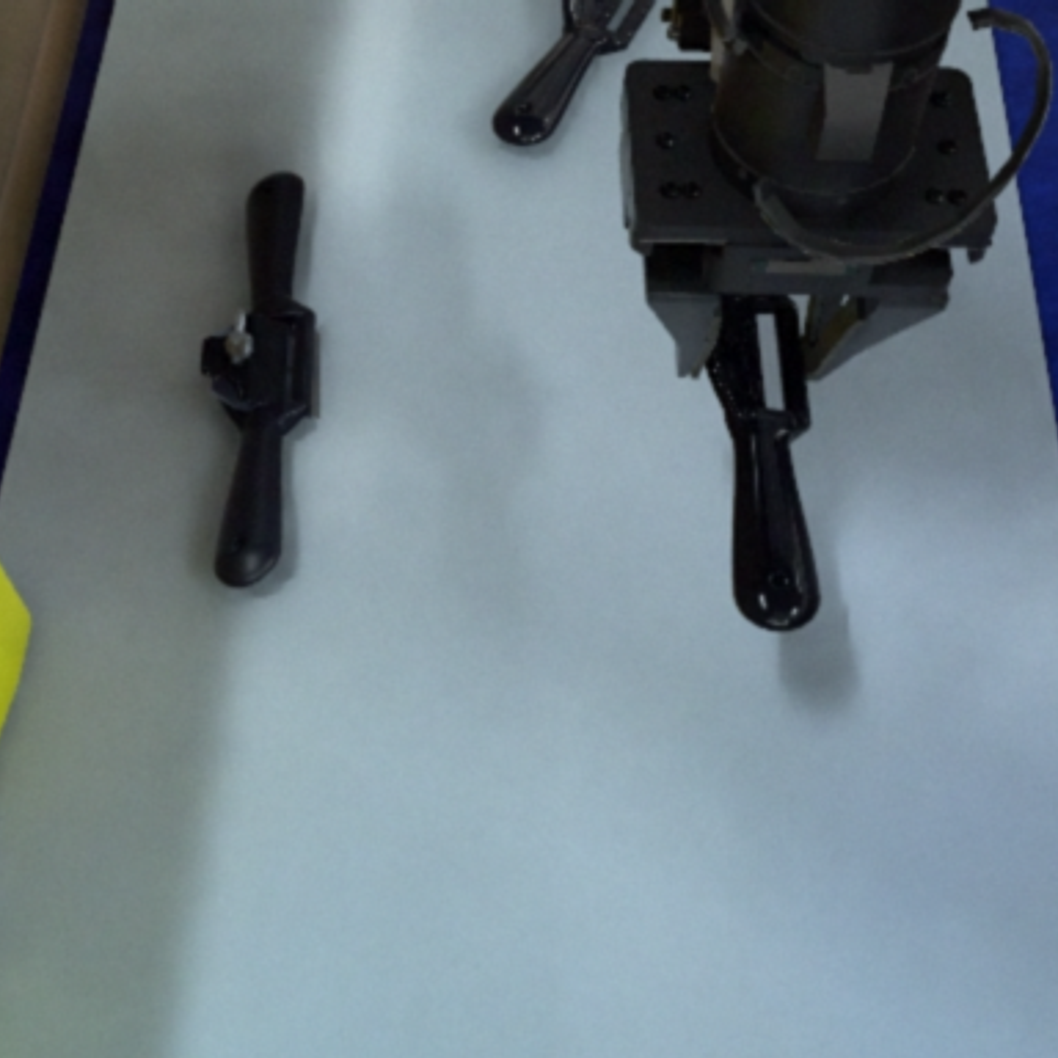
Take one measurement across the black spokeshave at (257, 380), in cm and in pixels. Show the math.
Actual size ≈ 4.1 cm
Edges: (210, 380), (319, 380)
Apparent size = 319 - 210 = 109 px
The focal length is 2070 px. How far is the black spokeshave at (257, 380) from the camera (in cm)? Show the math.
Depth = focal length × actual size / apparent size = 2070 × 4.1 / 109 = 77.9 cm
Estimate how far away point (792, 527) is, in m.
0.63
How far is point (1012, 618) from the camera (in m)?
0.69
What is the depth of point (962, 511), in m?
0.72
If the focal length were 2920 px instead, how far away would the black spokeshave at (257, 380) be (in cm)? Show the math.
Depth = focal length × actual size / apparent size = 2920 × 4.1 / 109 = 109.8 cm
